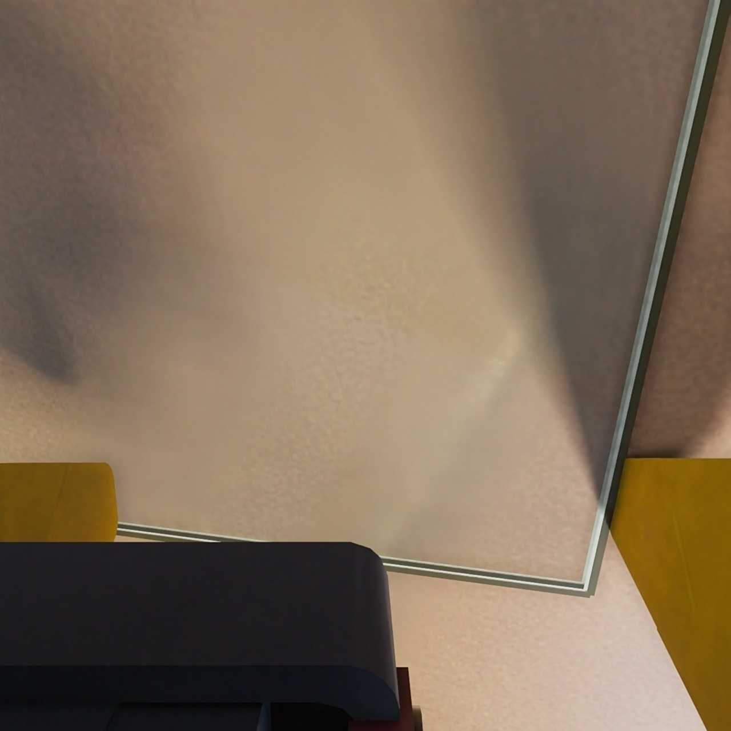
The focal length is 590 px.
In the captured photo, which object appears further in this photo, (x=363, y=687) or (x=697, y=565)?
(x=697, y=565)

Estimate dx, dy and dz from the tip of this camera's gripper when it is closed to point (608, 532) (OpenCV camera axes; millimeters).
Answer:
(46, 6, 1)

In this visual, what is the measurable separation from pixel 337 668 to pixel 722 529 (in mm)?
77

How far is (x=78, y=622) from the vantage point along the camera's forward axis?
0.022 metres

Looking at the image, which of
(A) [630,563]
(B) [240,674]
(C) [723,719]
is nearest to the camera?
(B) [240,674]

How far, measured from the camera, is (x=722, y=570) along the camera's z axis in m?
0.079

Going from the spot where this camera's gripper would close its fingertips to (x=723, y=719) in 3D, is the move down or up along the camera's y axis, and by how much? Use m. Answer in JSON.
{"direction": "down", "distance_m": 0.022}

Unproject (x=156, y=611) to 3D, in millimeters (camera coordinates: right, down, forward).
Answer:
(-8, 10, 23)

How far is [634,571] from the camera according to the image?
0.103m

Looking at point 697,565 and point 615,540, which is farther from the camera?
point 615,540

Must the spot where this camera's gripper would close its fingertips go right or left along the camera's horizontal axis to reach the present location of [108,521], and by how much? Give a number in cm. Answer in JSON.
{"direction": "left", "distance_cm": 4.7}

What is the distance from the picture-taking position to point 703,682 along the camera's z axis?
0.273ft

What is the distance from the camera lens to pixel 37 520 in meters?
0.086

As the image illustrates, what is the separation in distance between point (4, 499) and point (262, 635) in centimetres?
7.3

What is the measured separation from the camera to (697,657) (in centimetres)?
8.5

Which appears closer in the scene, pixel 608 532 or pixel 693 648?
pixel 693 648

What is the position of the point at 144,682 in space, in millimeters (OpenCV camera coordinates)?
(-8, 11, 20)

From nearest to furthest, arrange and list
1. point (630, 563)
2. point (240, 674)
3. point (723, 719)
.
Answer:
point (240, 674)
point (723, 719)
point (630, 563)

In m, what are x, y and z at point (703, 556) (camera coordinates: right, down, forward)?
(0.048, 0.027, 0.083)

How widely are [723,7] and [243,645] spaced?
0.322 feet

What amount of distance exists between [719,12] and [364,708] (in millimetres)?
97

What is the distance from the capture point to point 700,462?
0.275ft

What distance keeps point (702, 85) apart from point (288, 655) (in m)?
0.094

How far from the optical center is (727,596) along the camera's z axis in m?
0.078

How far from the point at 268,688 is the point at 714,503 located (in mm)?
80

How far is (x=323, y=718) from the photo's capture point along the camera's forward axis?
1.17 inches

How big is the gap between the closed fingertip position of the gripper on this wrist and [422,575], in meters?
0.025
